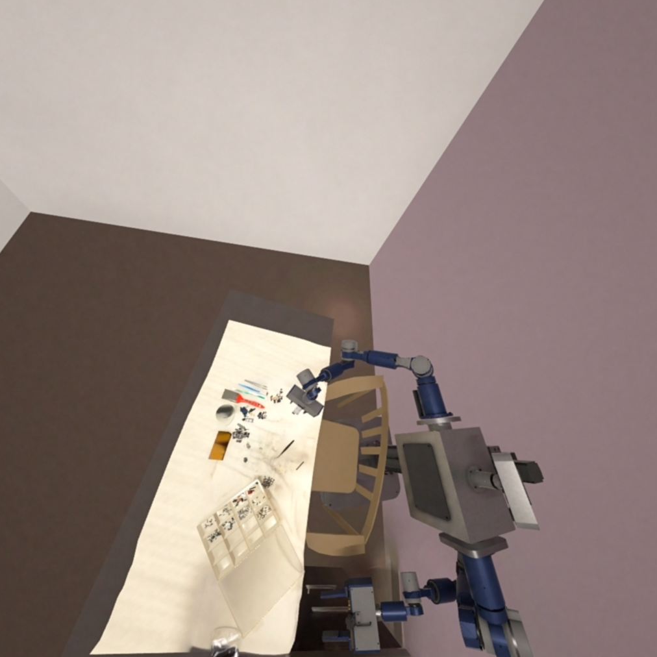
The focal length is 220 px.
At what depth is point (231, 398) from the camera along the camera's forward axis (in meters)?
1.029

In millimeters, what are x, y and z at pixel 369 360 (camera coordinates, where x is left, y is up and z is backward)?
(-176, -173, -932)

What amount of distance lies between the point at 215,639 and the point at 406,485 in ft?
2.598

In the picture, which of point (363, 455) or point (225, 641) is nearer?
point (225, 641)

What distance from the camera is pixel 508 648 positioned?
0.525 meters

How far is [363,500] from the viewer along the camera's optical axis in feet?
4.504

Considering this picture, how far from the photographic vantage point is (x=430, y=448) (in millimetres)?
727

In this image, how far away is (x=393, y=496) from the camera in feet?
4.706

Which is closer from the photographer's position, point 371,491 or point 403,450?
point 403,450

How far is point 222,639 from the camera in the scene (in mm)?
674

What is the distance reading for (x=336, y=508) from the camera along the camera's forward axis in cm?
131.1

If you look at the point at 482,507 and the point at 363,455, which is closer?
the point at 482,507

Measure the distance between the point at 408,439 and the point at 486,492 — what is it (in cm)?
26.0

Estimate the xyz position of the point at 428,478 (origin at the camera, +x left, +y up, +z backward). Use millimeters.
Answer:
(-337, -534, -723)

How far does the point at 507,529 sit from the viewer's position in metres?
0.618

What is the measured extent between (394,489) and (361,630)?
2.848ft
